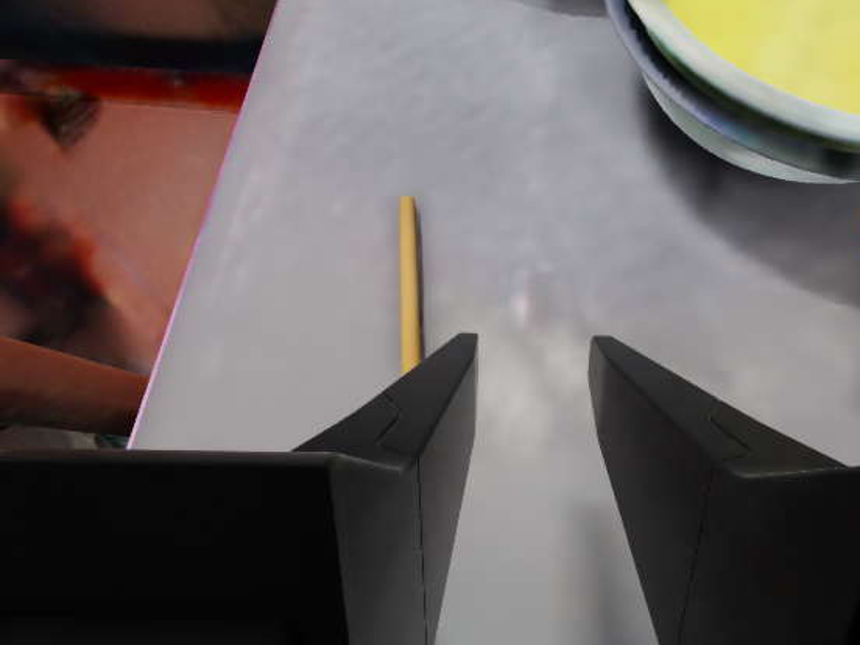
[request] left or right for the round bowl at [709, 134]
[reply] right
[request] The brown wooden chopstick at [408, 293] sideways from the fingers: how far, in centimetres? Count left as positive.
[reply] 4.1
[request] I need the approach-axis distance from the fingertips to the brown wooden chopstick at [408, 293]. Use centimetres.
[reply] 7.6
[request] On which side, left or right, of the fingers is the spot at [460, 126]?
[reply] left
[request] Could you tell me how far to the left or right the spot at [489, 518] is from the fingers, in centimetres? Use signs: + is left.
[reply] 1.0
[request] Ignoring left-right and up-down, how far ahead of the fingers along the tool axis is the round bowl at [709, 134], in centimetres?
[reply] 9.0
